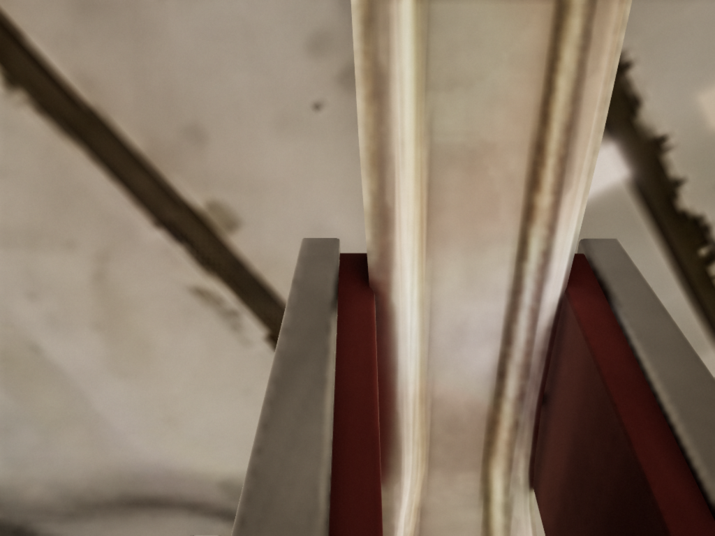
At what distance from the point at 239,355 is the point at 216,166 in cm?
6.3

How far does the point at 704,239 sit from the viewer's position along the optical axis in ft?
0.69

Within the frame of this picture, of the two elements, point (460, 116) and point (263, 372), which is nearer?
point (460, 116)

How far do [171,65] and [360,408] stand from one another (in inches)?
5.85

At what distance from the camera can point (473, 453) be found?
75 millimetres

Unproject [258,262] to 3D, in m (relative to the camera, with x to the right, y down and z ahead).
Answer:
(-0.027, -0.002, 0.214)

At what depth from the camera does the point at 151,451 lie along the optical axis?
0.841 ft

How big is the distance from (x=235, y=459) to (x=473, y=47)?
0.22 metres

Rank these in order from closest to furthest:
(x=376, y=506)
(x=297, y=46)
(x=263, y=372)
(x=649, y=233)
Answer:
(x=376, y=506) < (x=297, y=46) < (x=649, y=233) < (x=263, y=372)

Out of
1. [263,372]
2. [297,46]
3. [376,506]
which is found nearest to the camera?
[376,506]

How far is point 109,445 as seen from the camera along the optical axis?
0.835ft

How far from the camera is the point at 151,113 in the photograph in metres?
0.19

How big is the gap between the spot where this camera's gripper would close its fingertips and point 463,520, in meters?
0.02

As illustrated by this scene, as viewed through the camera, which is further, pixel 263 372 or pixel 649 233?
pixel 263 372

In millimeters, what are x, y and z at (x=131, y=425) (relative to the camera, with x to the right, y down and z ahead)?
(-73, 51, 249)

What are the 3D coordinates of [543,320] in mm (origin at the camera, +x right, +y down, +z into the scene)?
(16, 4, 65)

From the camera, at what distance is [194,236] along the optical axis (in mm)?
209

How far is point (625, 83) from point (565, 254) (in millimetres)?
139

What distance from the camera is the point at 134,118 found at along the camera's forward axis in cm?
18.9

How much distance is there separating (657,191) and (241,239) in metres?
0.11

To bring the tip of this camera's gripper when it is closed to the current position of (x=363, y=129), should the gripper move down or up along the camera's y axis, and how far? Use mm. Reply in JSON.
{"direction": "up", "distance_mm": 18}

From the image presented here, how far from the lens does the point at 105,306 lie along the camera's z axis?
222 mm

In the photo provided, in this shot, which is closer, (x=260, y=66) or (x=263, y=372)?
(x=260, y=66)

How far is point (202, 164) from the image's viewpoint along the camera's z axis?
0.645ft

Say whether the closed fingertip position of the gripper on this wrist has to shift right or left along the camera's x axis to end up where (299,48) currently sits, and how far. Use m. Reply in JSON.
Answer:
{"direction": "left", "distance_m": 0.023}

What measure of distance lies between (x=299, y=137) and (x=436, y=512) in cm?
12.9

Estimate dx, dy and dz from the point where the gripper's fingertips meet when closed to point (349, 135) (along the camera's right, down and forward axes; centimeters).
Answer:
(-1.1, -4.1, 11.6)
